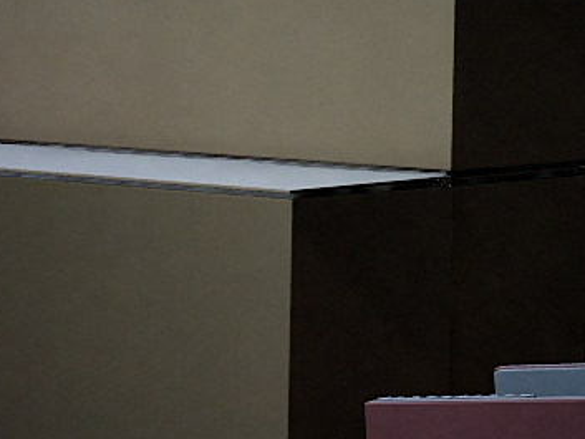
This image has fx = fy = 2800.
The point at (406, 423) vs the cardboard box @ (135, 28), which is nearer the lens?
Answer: point at (406, 423)
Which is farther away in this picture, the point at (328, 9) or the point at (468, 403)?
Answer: point at (328, 9)
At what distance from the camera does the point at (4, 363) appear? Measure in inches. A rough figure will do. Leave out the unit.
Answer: 37
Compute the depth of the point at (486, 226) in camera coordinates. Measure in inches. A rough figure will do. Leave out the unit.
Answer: 38
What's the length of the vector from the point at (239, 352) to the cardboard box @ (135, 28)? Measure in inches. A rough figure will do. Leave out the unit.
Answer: 7
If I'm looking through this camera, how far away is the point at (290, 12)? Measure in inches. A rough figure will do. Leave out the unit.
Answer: 39
